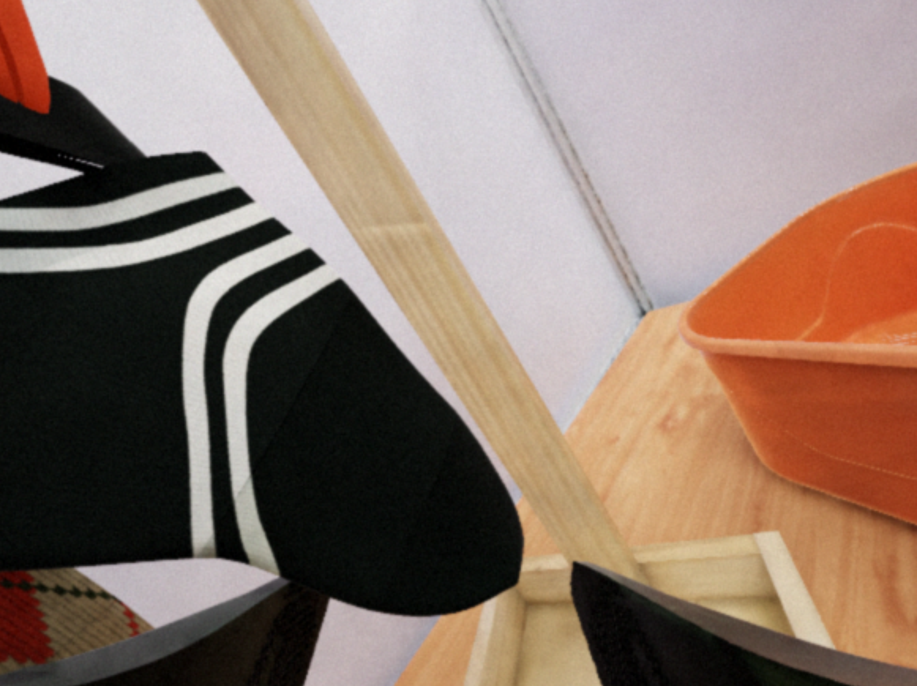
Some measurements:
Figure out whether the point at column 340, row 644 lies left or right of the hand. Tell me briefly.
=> Should be left.
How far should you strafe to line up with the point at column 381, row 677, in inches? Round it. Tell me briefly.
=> Around 3 in left.
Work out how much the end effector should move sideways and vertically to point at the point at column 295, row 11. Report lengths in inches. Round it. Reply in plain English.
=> 3 in left and 7 in up to line up with the point at column 295, row 11.
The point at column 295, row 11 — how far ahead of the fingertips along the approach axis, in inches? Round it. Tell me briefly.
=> 6 in in the pointing direction.
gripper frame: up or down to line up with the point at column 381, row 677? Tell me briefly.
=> Shift down.
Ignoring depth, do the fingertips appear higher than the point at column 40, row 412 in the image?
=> No.
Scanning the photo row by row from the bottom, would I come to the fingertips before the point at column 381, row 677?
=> No.
